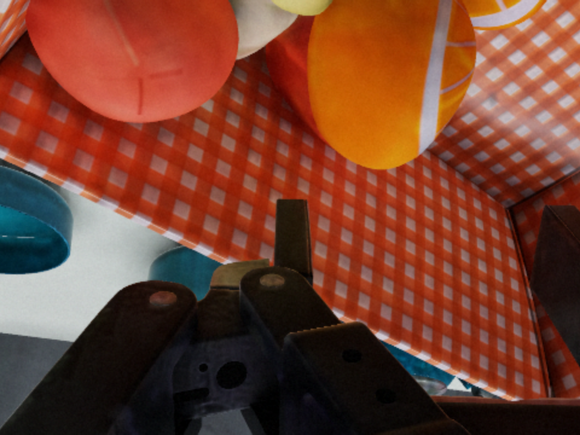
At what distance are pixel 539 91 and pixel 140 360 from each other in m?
0.23

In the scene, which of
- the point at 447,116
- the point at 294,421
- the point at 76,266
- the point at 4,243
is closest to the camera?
the point at 294,421

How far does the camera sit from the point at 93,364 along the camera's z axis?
0.10 m

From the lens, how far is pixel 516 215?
1.115 ft

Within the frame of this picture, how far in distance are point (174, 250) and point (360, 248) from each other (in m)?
0.28

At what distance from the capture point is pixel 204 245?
22.0cm

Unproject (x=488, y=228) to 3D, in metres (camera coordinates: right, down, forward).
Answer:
(0.088, 0.005, 0.325)

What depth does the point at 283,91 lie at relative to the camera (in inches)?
9.82

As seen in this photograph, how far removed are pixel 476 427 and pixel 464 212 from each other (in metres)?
0.23

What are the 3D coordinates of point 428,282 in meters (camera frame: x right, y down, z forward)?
(0.053, 0.025, 0.282)

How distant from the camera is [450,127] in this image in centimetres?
30.9

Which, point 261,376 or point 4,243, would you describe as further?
point 4,243

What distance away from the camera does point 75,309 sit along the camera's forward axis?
2.169 feet

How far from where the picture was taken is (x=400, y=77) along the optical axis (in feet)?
0.59

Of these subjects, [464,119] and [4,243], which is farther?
[4,243]

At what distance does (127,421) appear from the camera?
0.10 metres

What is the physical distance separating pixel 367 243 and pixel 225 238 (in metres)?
0.06
